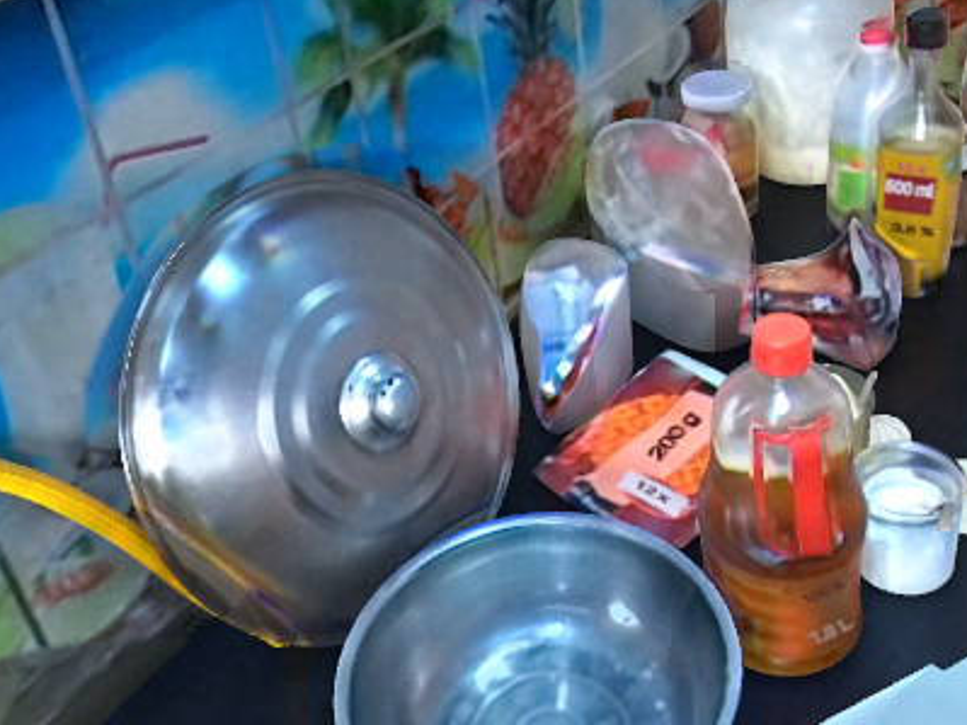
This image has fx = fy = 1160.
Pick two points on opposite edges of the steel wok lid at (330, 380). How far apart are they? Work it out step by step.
Real size ≈ 31.6 cm
Edge pixels: (147, 534), (477, 259)
Size in the image = √((477 - 147)² + (534 - 259)²) = 430 px
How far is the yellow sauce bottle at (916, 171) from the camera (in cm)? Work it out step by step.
Real size ≈ 7.8 cm
Edge pixels: (872, 168), (962, 176)
Size in the image = √((962 - 872)² + (176 - 168)²) = 90 px
Distance = focal length · real size / size in the image = 1160 · 7.8 / 90 = 100.5 cm
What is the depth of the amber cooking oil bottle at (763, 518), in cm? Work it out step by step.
Real size ≈ 10.5 cm
Edge pixels: (698, 518), (867, 518)
Size in the image = 867 - 698 = 169 px
Distance = focal length · real size / size in the image = 1160 · 10.5 / 169 = 72.1 cm
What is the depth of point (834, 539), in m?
0.714
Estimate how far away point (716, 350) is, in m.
1.071
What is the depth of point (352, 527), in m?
0.784
